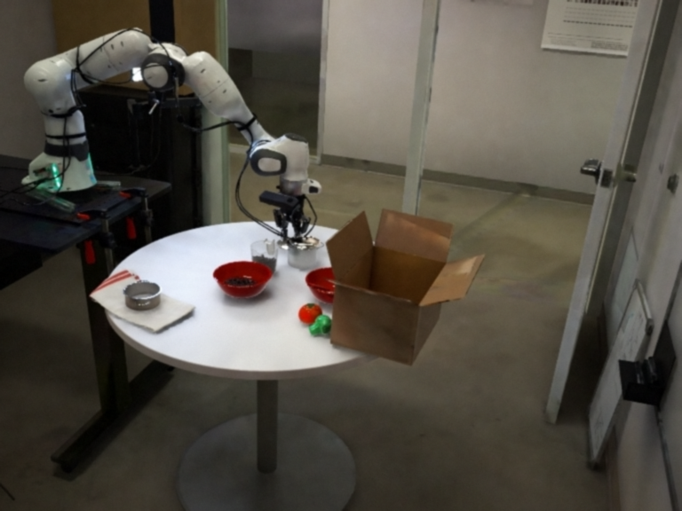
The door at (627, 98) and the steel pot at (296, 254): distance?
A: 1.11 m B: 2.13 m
A
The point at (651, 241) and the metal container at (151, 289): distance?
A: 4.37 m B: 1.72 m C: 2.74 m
B
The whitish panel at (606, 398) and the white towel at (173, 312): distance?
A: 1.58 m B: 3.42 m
A
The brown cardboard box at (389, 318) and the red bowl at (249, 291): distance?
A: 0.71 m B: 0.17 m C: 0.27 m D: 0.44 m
D
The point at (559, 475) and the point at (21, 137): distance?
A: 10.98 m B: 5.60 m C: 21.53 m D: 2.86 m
D
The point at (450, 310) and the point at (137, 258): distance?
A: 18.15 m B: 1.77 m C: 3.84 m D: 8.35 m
B
